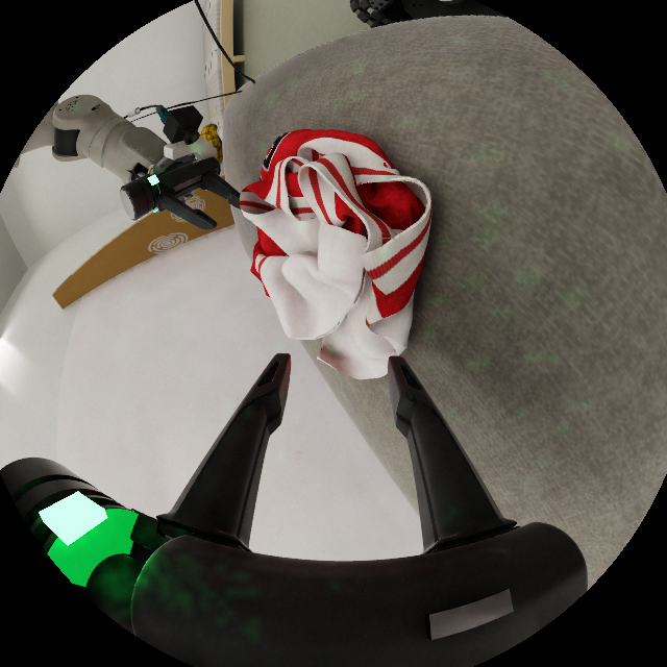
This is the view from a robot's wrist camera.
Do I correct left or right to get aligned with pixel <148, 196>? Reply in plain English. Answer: To line up with pixel <148, 196>, the gripper must shift left.
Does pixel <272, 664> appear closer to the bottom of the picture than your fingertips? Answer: Yes.
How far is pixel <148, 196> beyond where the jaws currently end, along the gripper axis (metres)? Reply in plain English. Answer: Along where the gripper points, the separation between its tips and pixel <148, 196> is 0.129 metres.
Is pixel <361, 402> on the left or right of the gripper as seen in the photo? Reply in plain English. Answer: To reach pixel <361, 402>, the hand has to go right.
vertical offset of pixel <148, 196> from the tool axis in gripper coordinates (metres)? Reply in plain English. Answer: The up/down move of the end effector in its own frame that lines it up with pixel <148, 196> is 0.096 metres up.
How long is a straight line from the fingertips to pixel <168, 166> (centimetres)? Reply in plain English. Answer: The straight-line distance between the gripper tips and pixel <168, 166> is 29.0 centimetres.
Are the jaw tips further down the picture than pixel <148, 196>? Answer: Yes.
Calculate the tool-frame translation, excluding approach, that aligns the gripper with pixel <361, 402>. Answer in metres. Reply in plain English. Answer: The alignment correction needed for pixel <361, 402> in the end effector's frame is 0.023 metres right and 0.112 metres down.
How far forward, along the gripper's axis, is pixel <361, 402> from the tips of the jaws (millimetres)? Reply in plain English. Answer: In the gripper's forward direction, the gap from the tips to pixel <361, 402> measures 83 millimetres.
